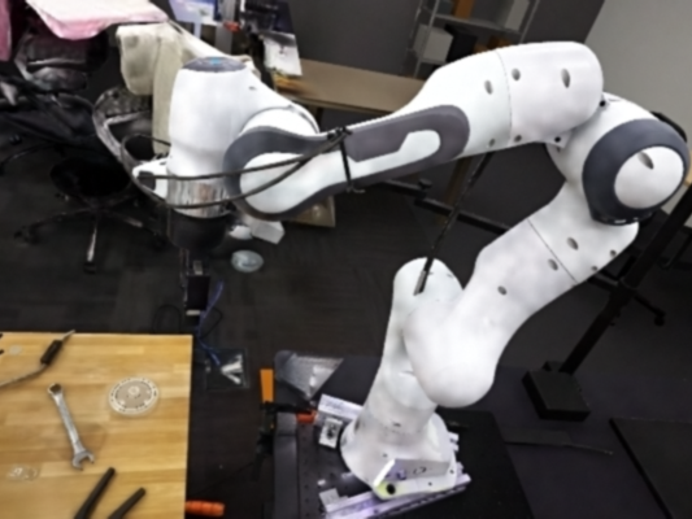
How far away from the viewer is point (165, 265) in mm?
2488

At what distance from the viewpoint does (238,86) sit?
21.66 inches

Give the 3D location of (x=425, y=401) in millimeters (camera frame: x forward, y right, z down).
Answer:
(781, 122, 220)

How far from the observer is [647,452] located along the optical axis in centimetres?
116.0

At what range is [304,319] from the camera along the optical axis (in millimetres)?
2409

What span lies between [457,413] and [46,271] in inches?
78.34

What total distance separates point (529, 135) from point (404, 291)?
298mm

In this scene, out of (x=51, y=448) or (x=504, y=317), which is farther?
(x=51, y=448)

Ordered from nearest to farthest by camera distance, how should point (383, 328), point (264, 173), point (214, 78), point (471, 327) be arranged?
1. point (264, 173)
2. point (214, 78)
3. point (471, 327)
4. point (383, 328)

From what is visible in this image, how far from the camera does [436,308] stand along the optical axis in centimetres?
70.3

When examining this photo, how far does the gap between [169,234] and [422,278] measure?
0.35 m

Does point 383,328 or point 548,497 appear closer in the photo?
point 548,497

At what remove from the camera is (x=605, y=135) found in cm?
53.6

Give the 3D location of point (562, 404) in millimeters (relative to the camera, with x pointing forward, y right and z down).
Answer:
(1189, 509, 340)

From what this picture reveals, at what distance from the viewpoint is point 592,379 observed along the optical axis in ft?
4.42

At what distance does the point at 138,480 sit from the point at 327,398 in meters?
0.38

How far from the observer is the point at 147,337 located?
1158mm
